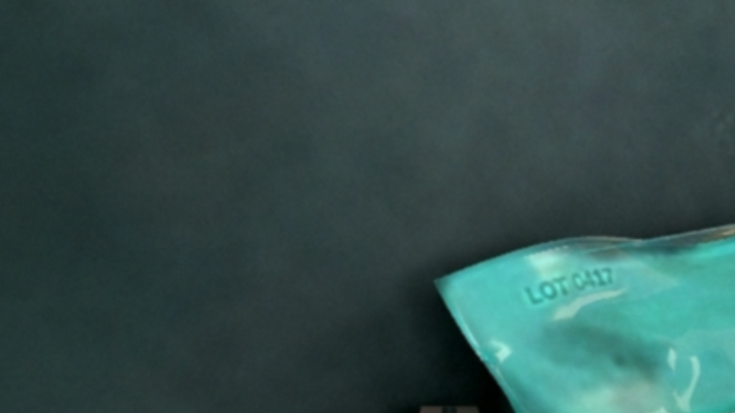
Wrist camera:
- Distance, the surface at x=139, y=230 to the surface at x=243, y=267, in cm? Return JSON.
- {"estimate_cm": 2.3}
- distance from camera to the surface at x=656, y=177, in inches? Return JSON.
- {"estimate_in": 7.0}
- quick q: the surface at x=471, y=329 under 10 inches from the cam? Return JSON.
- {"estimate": true}
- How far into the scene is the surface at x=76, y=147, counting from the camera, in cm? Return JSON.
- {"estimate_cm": 13.4}
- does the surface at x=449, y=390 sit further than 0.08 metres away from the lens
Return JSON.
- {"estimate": true}
